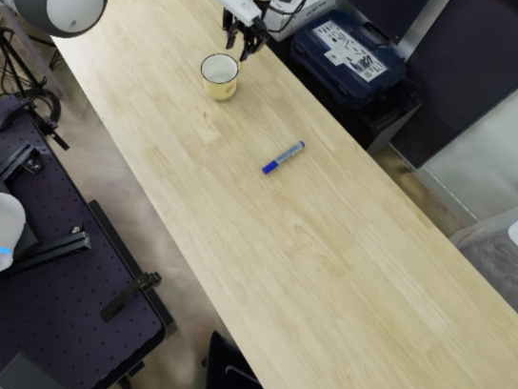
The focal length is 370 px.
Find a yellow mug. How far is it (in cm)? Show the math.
Pixel: (225, 71)
Edge pixels: (221, 53), (221, 99)
Apparent span = 99 - 53 = 46 px
Physical span ≈ 11.8 cm
Depth = focal length · physical span / apparent span = 370 · 11.8 / 46 = 94.9 cm
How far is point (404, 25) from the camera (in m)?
1.209
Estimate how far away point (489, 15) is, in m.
1.035
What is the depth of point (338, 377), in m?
0.707
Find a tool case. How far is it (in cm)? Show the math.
Pixel: (360, 76)
Edge pixels: (312, 20), (384, 91)
Apparent span = √((384 - 312)² + (91 - 20)²) = 101 px
Physical span ≈ 38.7 cm
Depth = focal length · physical span / apparent span = 370 · 38.7 / 101 = 141.8 cm
